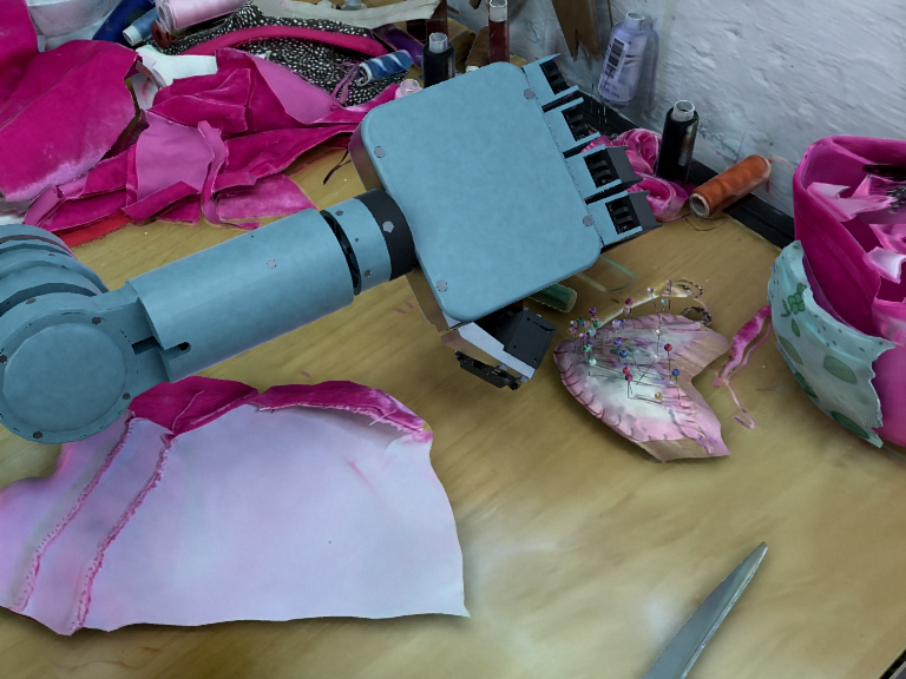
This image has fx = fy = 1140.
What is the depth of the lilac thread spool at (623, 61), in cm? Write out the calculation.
Physical size ≈ 6.4 cm
Endpoints: (612, 108), (636, 13)
Size in the image = √((636 − 612)² + (108 − 13)²) = 98 px
Distance from the camera = focal length × physical size / size in the image = 1140 × 6.4 / 98 = 74.4 cm
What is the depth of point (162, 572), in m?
0.536
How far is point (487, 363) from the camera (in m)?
0.527
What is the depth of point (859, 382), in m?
0.527
